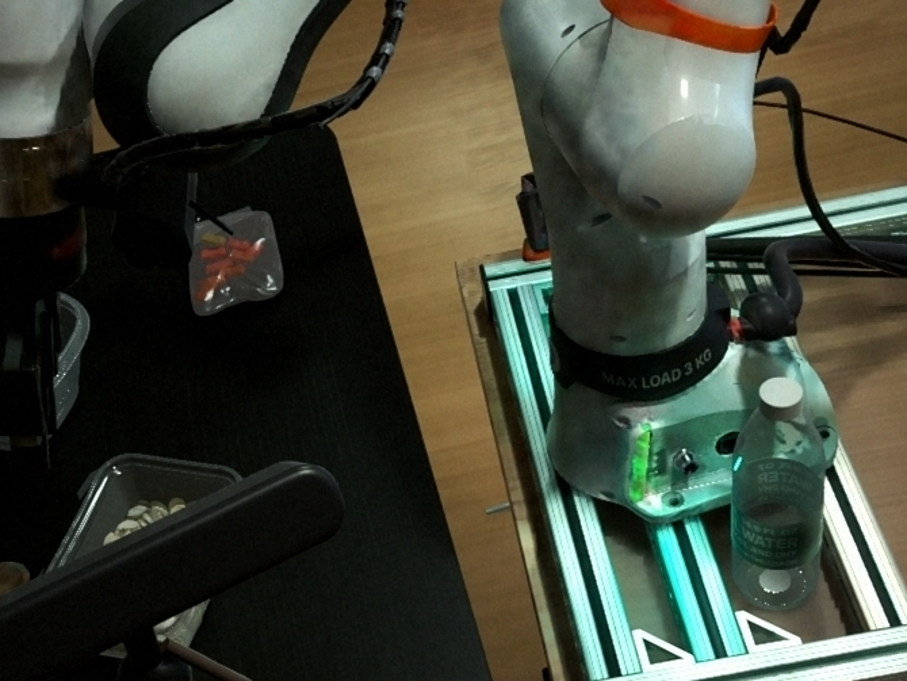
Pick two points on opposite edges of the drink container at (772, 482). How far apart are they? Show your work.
Real size ≈ 6.3 cm
Edges: (731, 507), (822, 511)
Apparent size = √((822 − 731)² + (511 − 507)²) = 91 px
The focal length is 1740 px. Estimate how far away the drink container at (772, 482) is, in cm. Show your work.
Depth = focal length × real size ÷ apparent size = 1740 × 6.3 ÷ 91 = 120.5 cm
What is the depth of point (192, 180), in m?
1.027
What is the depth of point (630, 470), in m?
1.302
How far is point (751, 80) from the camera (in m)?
1.078
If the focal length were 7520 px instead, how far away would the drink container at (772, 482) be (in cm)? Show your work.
Depth = focal length × real size ÷ apparent size = 7520 × 6.3 ÷ 91 = 520.6 cm
